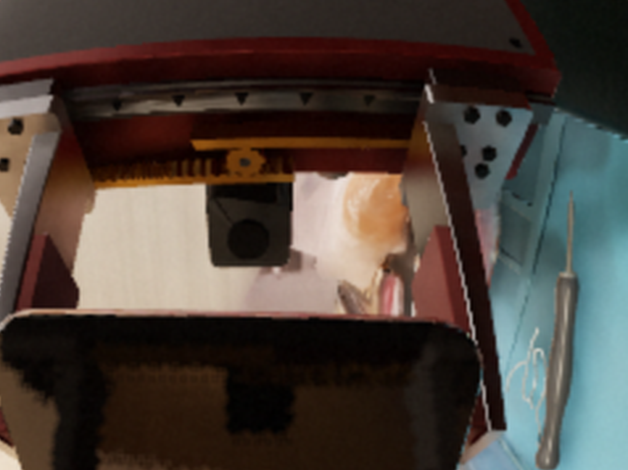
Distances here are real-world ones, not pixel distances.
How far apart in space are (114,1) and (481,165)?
0.105m

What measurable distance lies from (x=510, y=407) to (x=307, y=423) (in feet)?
0.895

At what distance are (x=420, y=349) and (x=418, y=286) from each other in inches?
1.75

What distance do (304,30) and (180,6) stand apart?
3.4 cm

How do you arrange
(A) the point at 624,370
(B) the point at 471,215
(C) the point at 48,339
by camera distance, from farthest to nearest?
(A) the point at 624,370 > (B) the point at 471,215 > (C) the point at 48,339

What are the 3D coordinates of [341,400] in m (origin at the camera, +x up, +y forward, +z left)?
(-0.024, 0.081, -0.004)

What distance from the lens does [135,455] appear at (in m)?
0.083

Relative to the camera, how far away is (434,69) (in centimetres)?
12.9

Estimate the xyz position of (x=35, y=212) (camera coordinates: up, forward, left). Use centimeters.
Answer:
(0.6, 10.6, 5.7)

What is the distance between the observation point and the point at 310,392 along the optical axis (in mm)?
80

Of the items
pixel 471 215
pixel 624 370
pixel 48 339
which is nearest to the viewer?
pixel 48 339

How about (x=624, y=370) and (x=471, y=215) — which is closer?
(x=471, y=215)

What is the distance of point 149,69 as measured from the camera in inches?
4.98

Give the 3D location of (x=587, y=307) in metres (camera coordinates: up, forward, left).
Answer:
(-0.030, 0.249, -0.132)

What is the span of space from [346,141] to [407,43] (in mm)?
29

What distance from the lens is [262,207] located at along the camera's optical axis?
0.159 metres

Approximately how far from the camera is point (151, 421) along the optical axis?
80 mm

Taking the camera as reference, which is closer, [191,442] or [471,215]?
[191,442]

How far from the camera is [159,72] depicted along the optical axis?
127 millimetres

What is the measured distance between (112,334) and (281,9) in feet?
0.319

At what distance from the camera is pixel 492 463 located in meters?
0.302

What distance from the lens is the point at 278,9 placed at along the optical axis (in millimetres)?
137
